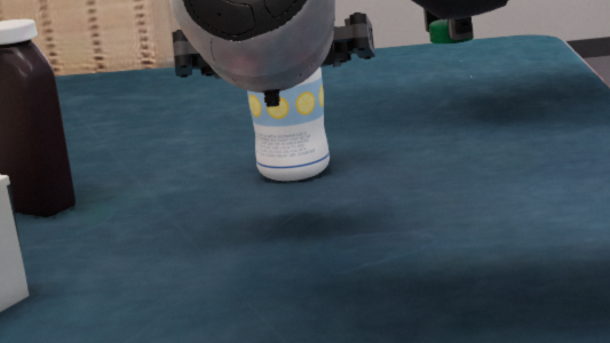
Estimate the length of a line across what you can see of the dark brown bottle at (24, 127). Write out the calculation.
Real size ≈ 14.6 cm
Endpoints: (10, 43), (39, 217)
Apparent size = √((39 - 10)² + (217 - 43)²) = 176 px
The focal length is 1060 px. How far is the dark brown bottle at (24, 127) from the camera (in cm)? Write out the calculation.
Distance = focal length × real size / apparent size = 1060 × 14.6 / 176 = 87.9 cm
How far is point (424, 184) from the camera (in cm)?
88.7
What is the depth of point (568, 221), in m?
0.78
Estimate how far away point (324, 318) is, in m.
0.66
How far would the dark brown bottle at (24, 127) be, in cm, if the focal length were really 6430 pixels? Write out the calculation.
Distance = focal length × real size / apparent size = 6430 × 14.6 / 176 = 533.4 cm
